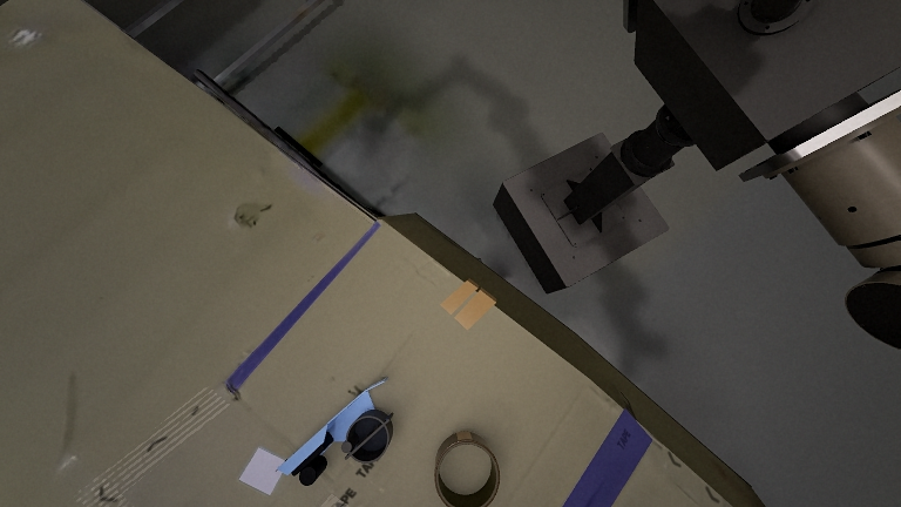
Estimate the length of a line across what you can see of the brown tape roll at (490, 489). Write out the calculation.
Physical size ≈ 9.9 cm
Edge pixels: (434, 469), (499, 469)
Apparent size = 499 − 434 = 65 px
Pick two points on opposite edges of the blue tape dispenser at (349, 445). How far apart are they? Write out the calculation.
Physical size ≈ 8.4 cm
Edge pixels: (328, 421), (365, 463)
Apparent size = √((365 − 328)² + (463 − 421)²) = 56 px
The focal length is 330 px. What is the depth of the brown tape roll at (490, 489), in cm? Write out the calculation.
Distance from the camera = focal length × physical size ÷ apparent size = 330 × 9.9 ÷ 65 = 50.3 cm
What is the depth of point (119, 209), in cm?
63.3
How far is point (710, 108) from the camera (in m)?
0.518
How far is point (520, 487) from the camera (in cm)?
54.4
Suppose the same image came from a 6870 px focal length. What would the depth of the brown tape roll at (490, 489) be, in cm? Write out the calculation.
Distance from the camera = focal length × physical size ÷ apparent size = 6870 × 9.9 ÷ 65 = 1046.4 cm
